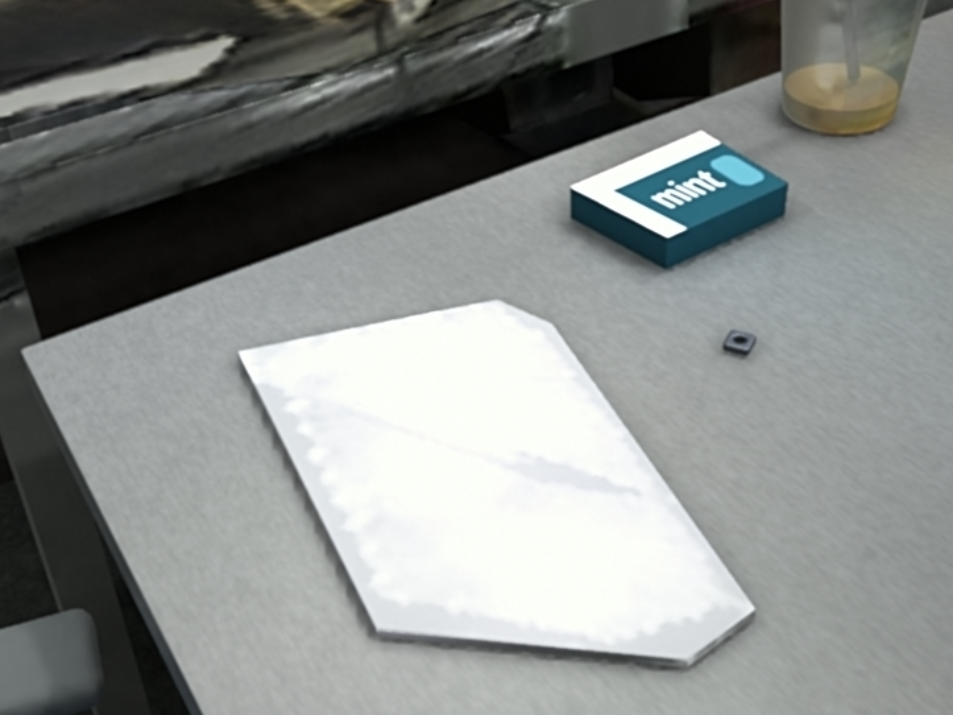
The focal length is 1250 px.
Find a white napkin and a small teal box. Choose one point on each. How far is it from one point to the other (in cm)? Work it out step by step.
White napkin: at (385, 420), depth ≈ 55.6 cm
Small teal box: at (629, 210), depth ≈ 64.4 cm
Difference in the image plane ≈ 16.4 cm
Depth difference = 64.4 - 55.6 = 8.8 cm
Total distance = √(difference in the image plane² + depth difference²) = √(16.4² + 8.8²) = 18.6 cm
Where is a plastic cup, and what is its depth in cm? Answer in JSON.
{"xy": [857, 24], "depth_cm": 67.4}
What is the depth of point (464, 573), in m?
0.478
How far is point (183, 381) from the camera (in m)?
0.605
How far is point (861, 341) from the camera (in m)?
0.570
